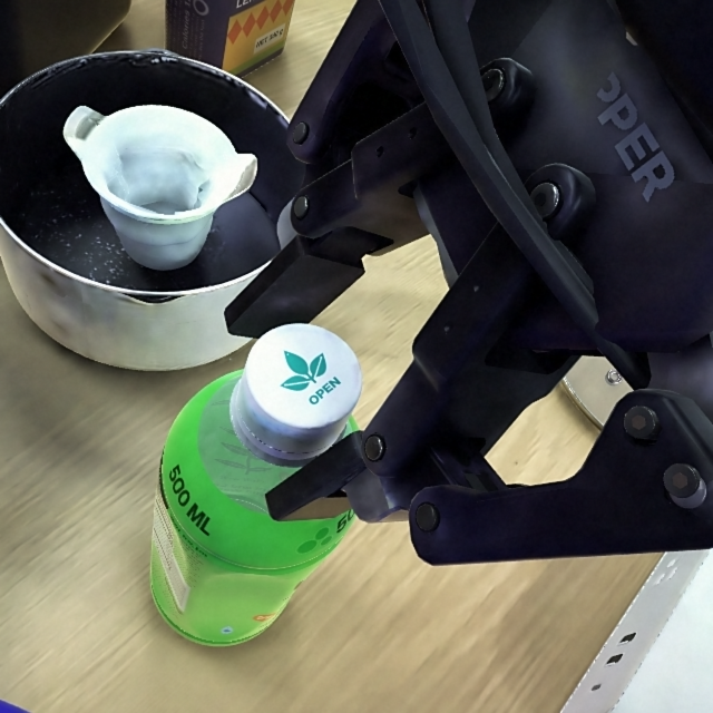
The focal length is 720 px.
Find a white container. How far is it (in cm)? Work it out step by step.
Pixel: (175, 203)
Edges: (108, 218), (189, 112)
Size in pixels = sqrt((189 - 108)^2 + (218 - 112)^2) = 133 px
Actual size ≈ 7.2 cm
Depth = focal length * actual size / size in pixels = 720 * 7.2 / 133 = 39.0 cm
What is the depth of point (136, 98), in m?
0.422
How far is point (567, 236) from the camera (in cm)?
11.5
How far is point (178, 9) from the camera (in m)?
0.464
